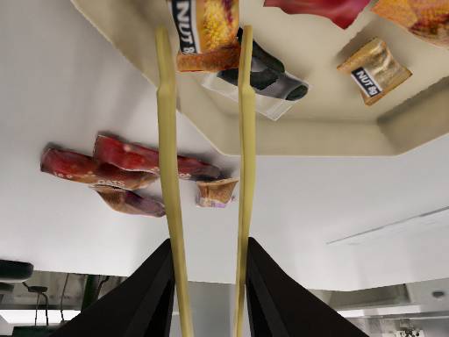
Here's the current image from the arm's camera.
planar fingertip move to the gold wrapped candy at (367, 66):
right: 8 cm, up: 6 cm
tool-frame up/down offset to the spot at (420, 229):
down: 20 cm
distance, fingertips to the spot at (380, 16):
13 cm
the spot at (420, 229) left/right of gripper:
right
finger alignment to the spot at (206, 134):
left: 0 cm, up: 2 cm
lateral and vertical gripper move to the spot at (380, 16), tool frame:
right: 8 cm, up: 8 cm
